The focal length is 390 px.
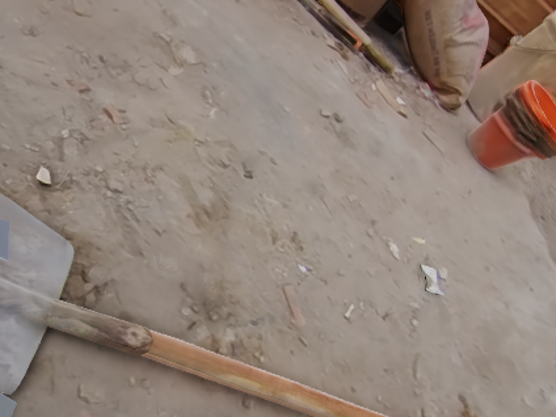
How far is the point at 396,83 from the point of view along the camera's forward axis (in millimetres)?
1560

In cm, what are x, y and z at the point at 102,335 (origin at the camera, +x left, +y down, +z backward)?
(23.2, 16.7, -46.5)

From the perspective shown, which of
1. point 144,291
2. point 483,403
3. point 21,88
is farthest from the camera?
point 483,403

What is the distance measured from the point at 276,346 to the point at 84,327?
34.1 cm

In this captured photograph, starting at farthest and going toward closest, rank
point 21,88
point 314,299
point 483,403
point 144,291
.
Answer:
1. point 483,403
2. point 314,299
3. point 21,88
4. point 144,291

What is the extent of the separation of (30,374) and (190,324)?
0.244 m

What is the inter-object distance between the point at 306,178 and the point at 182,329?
0.503 metres

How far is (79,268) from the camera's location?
1.716ft

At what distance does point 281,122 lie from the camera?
3.269 feet

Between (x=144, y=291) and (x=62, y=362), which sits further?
(x=144, y=291)

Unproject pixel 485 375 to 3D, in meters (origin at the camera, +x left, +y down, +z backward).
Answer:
(-0.508, 0.430, -1.045)

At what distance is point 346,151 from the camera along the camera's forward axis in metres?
1.106

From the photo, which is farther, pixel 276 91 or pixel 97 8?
pixel 276 91

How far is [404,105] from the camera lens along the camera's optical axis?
4.924 feet

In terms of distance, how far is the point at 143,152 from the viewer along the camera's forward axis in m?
0.711

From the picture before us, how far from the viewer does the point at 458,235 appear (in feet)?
4.236

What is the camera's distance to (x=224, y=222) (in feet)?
2.454

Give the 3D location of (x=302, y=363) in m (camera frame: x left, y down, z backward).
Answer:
(-0.040, 0.283, -0.690)

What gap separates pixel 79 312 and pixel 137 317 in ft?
0.323

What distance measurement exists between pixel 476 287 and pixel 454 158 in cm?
51.2

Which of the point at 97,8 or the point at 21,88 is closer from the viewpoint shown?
the point at 21,88

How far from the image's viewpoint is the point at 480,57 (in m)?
1.671

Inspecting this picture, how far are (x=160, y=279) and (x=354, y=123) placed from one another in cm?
78.8
